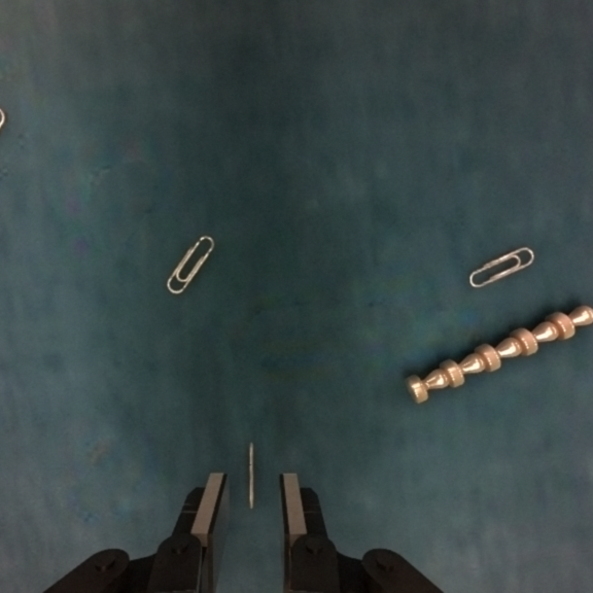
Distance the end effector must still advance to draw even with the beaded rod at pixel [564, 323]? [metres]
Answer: 0.016 m
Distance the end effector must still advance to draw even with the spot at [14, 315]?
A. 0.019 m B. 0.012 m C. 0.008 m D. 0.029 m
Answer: D. 0.029 m
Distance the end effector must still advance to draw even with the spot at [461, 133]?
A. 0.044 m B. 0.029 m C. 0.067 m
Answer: B. 0.029 m
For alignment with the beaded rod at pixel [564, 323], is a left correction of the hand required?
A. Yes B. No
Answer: B. No
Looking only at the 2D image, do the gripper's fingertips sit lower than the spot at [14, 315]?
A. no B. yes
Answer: B. yes
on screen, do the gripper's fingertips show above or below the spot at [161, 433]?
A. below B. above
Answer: A. below
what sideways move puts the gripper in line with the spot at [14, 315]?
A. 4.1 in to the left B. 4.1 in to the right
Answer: A. 4.1 in to the left
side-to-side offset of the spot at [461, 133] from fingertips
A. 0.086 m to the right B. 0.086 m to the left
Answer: A. 0.086 m to the right
